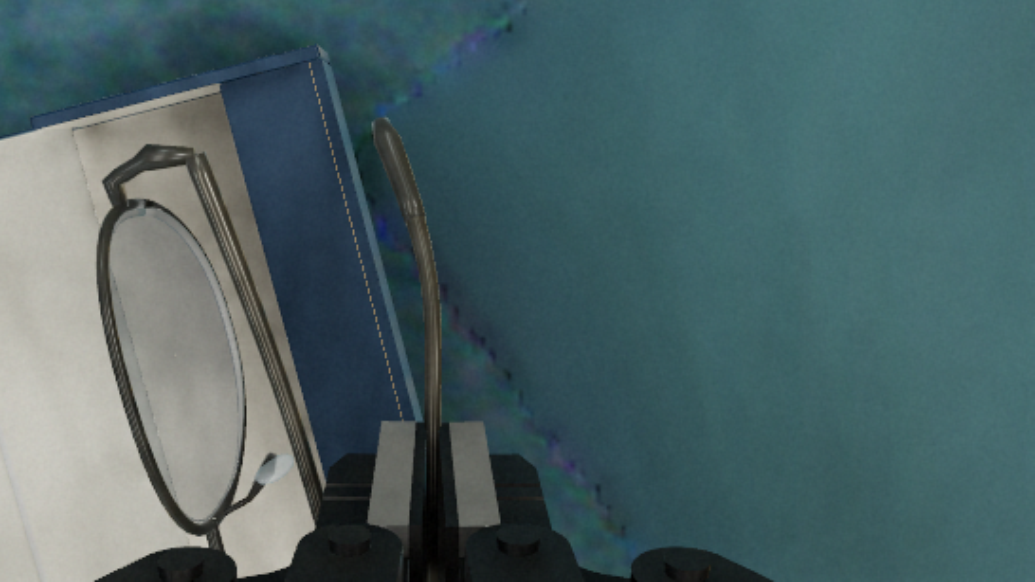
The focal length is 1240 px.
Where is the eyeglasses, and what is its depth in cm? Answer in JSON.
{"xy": [148, 317], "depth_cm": 18.9}
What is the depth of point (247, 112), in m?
0.205
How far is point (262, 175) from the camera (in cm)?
20.6
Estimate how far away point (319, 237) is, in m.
0.207
